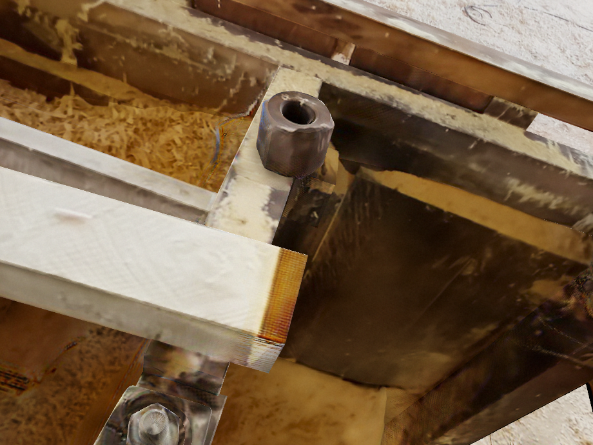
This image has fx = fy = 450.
(1) Estimate the distance that separates the dark nut seen at <291, 141> and the pale wood block seen at <163, 276>. Measure in millimetres.
Solution: 120
(2) Please determine how far apart pixel <134, 320> and pixel <33, 194> are. Measure in millimetres.
Solution: 71
(3) How long would a straight line from pixel <293, 289> to pixel <64, 313> be? Measure in millimetres.
Solution: 100
(4) Guess how far the dark nut seen at <291, 141> is from the lens. Measure in millimetres.
Solution: 267
(5) the camera and the pale wood block seen at <163, 276> more than 400 mm apart?
Solution: No.
(6) the depth at pixel <134, 320>? Measure in millimetres.
Solution: 188
(7) What is the depth value of pixel <64, 313>? Measure in millimetres.
Solution: 196
(8) Quick one: depth of pixel <155, 235>? Measure in millimetres.
Solution: 197
